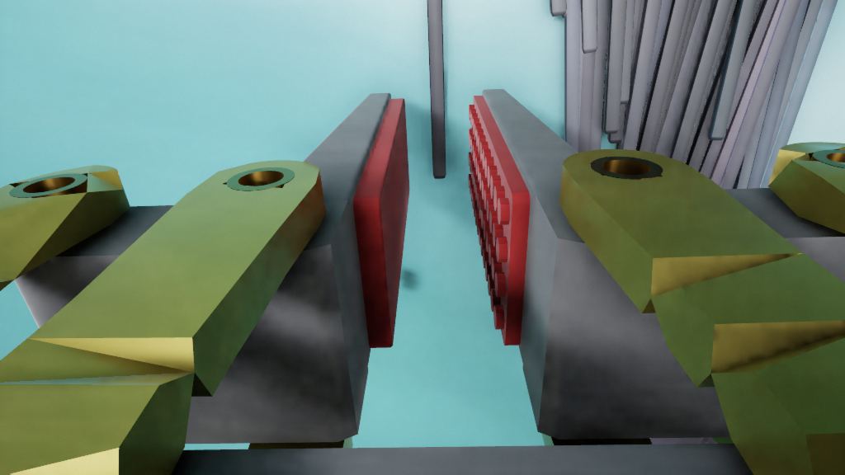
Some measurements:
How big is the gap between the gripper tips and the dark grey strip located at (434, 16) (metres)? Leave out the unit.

0.030

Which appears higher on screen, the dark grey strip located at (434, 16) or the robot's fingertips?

the dark grey strip located at (434, 16)

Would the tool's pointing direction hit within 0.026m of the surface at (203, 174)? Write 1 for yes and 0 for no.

0

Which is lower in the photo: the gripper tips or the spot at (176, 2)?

the gripper tips

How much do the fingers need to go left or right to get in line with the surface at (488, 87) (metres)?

right: 0.012

